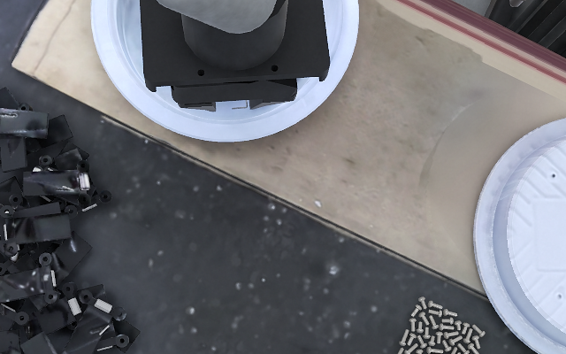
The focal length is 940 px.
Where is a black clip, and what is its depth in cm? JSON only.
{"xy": [49, 187], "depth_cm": 60.7}
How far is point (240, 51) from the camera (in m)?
0.49
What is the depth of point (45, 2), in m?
0.65
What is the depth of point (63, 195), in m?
0.61
